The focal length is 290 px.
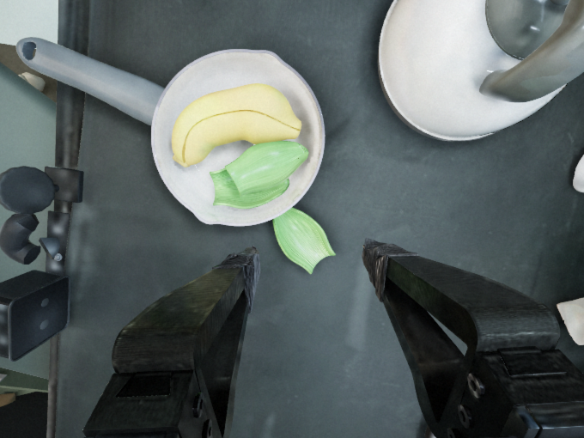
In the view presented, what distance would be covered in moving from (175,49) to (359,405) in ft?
1.070

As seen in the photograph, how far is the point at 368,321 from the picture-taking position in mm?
252

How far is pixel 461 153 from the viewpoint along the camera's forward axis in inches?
9.09

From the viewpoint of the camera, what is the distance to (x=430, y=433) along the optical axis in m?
0.256

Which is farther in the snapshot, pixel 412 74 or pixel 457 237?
pixel 457 237

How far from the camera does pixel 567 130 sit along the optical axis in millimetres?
231

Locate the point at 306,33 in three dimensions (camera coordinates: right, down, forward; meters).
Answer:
(0.010, -0.137, 0.212)

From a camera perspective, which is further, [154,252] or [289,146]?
[154,252]

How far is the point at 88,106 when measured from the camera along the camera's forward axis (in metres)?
0.214

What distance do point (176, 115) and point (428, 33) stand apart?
0.169 m

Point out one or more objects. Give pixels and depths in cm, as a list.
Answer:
- white rounded container (452,48): 15.9 cm
- yellow toy food (251,118): 18.1 cm

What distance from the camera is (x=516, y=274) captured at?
0.819 feet

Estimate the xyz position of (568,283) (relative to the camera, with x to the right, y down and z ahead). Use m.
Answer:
(0.234, 0.054, 0.253)

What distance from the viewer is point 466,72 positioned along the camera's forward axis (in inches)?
6.34

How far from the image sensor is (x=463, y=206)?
23.8cm

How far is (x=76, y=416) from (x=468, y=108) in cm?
38.1

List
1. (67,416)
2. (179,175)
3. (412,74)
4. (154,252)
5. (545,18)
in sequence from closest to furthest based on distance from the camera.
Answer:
1. (545,18)
2. (412,74)
3. (179,175)
4. (154,252)
5. (67,416)

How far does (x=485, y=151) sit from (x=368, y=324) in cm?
16.8
